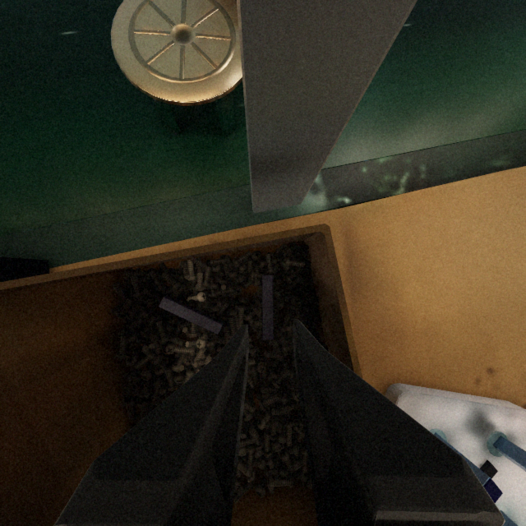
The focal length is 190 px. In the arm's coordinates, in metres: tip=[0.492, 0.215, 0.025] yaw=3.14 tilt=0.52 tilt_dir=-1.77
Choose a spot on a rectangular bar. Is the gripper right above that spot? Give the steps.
Rectangular bar: at (265, 320)
Going straight down, the gripper lands at: (264, 315)
Gap right in the picture: about 0.001 m
Gap up in the picture: about -0.005 m
Picture right, in the arm's axes = (cos(yaw), sin(yaw)) = (cos(3.14), sin(3.14)) = (-1.000, 0.002)
Picture up, in the arm's axes = (-sin(yaw), cos(yaw)) = (-0.002, -1.000)
Move = gap right * picture right + gap up * picture up = 0.001 * (-1.000, 0.002) + (-0.005) * (-0.002, -1.000) = (-0.001, 0.005) m
New position = tip + move = (0.492, 0.215) + (-0.001, 0.005) = (0.491, 0.220) m
Length of the move = sqrt((-0.001)^2 + 0.005^2) = 0.005 m
Lined up (within 0.02 m)? 0.005 < 0.02, so yes
